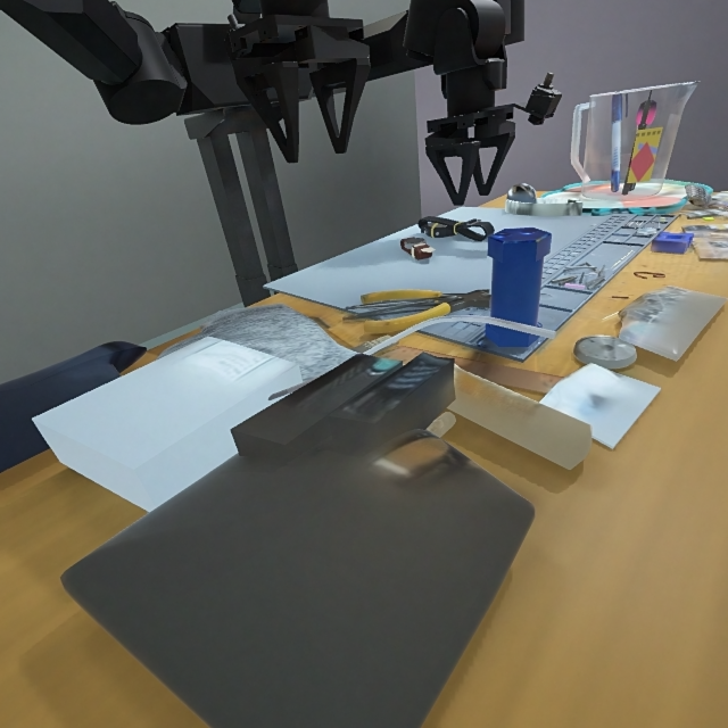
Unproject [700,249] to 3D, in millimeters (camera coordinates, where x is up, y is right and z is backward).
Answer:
(118, 346, -423)

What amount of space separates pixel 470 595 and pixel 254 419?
4.47 inches

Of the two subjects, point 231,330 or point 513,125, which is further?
point 513,125

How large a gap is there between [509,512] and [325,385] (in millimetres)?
102

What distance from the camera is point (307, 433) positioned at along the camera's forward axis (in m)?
0.179

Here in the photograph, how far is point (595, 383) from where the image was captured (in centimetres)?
25.3

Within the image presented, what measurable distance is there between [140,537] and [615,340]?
0.991 feet

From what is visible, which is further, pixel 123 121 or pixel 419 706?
pixel 123 121

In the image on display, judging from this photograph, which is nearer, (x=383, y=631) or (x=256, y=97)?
(x=383, y=631)

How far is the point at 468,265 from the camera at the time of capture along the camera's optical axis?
0.469m

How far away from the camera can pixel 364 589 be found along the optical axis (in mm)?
126

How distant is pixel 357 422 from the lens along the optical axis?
0.176 m

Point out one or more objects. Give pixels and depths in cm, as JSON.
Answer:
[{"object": "twine roll", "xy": [575, 444], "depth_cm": 19.1}, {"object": "blue hexagonal column", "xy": [514, 270], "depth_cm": 27.6}, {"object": "clear plastic measuring jug", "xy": [625, 159], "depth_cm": 58.6}, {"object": "blue holder block", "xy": [673, 245], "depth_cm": 42.9}, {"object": "black strap watch", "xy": [448, 226], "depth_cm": 57.5}]

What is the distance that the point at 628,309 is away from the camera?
12.29 inches

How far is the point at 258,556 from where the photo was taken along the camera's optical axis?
13.8 centimetres

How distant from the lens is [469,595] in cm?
12.9

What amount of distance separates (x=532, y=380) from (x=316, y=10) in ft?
1.102

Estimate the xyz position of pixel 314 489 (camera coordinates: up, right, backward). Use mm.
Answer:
(-48, -19, -158)
